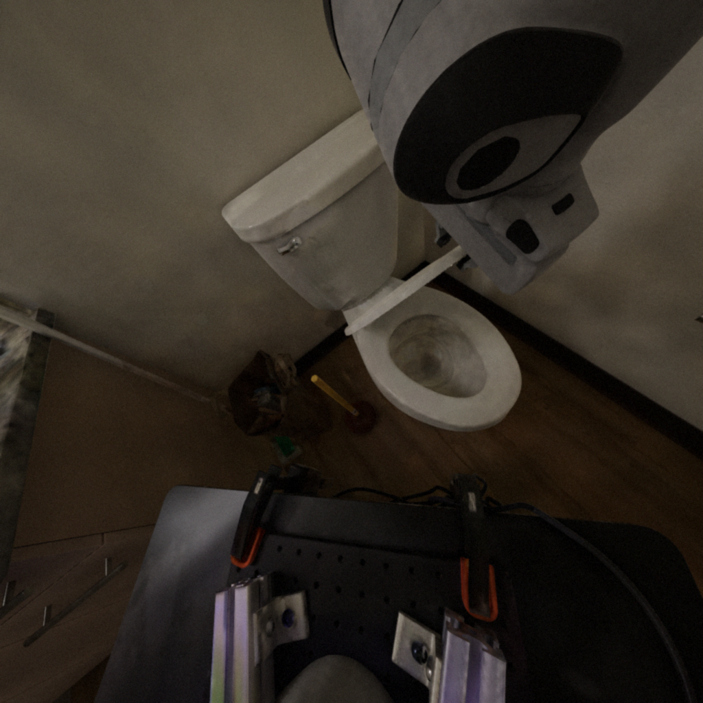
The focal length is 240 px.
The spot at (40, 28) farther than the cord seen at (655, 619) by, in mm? approx. 184 mm
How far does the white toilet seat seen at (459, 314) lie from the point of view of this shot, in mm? approx. 702 mm
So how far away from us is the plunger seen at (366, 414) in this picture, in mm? approx. 1048 mm
